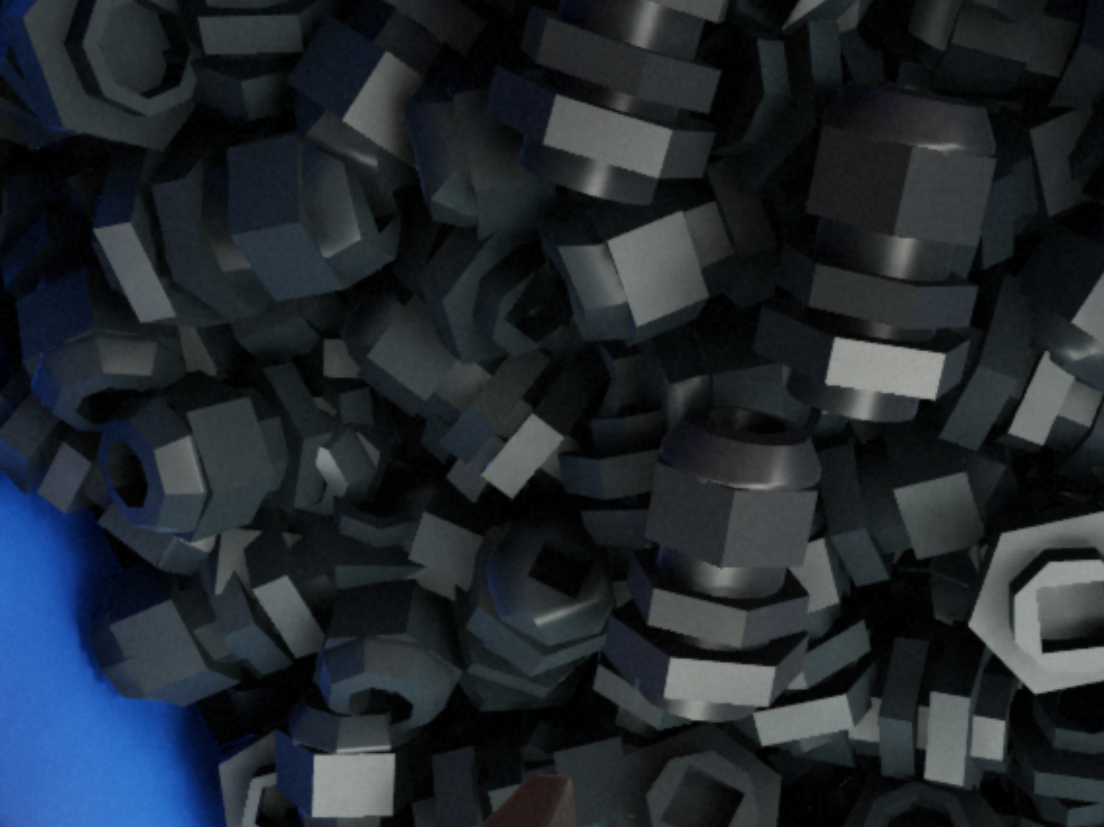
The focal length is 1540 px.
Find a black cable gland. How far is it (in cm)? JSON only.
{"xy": [917, 159], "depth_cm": 15.2}
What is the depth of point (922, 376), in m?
0.160
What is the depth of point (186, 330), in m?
0.196
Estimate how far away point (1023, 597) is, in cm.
17.6
